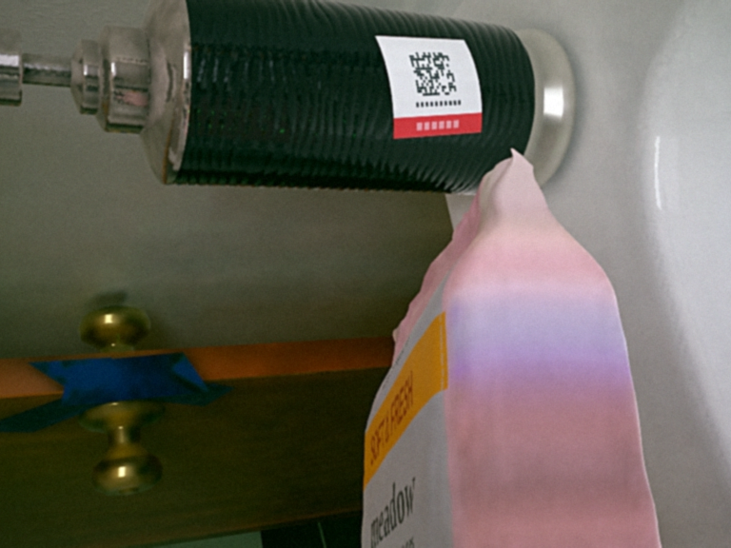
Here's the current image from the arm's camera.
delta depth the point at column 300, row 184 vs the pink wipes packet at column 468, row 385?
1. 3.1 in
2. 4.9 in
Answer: 2
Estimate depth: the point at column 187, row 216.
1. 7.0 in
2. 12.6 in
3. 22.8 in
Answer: 3
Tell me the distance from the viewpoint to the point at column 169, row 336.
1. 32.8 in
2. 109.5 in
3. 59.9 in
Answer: 1
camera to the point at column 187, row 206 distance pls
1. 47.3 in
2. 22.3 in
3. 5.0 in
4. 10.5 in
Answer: 2
